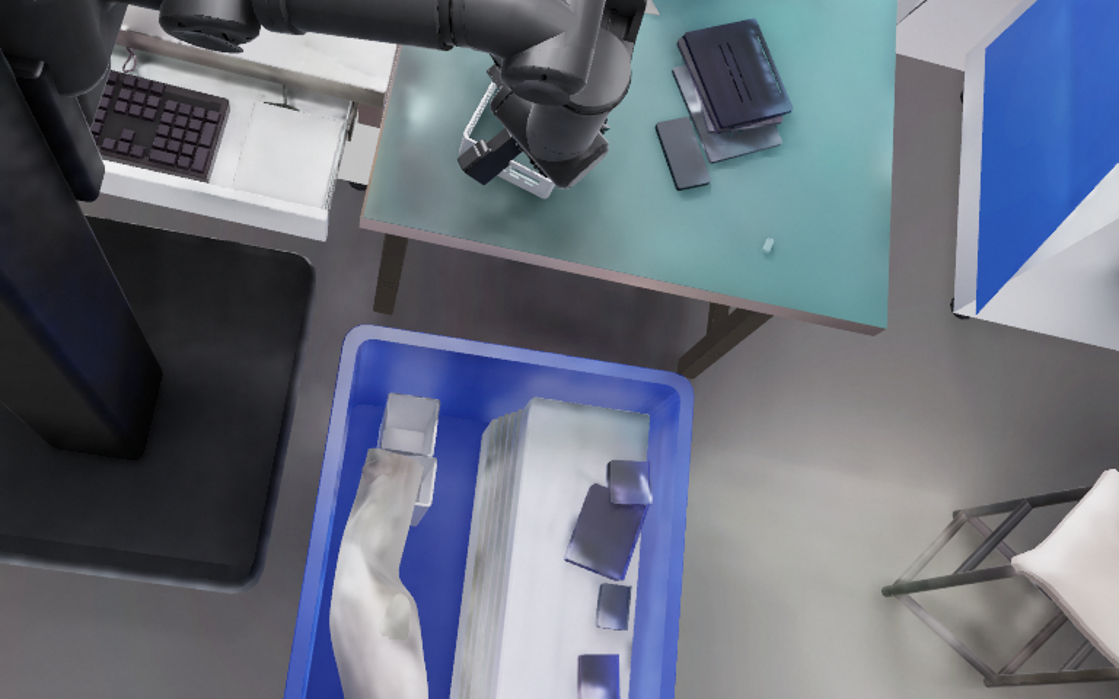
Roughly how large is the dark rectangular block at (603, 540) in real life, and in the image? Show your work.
Real span ≈ 10.2 cm
Opposite edges: (592, 572), (617, 504)
Span in the image = sqrt((617 - 592)^2 + (572 - 504)^2) = 72 px
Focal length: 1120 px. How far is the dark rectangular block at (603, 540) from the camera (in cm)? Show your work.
Depth = focal length * real span / span in the image = 1120 * 10.2 / 72 = 158.7 cm
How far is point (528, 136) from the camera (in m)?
1.204
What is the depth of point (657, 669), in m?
1.505
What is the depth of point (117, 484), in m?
1.819
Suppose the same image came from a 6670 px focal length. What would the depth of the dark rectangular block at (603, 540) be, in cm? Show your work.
Depth = focal length * real span / span in the image = 6670 * 10.2 / 72 = 944.9 cm
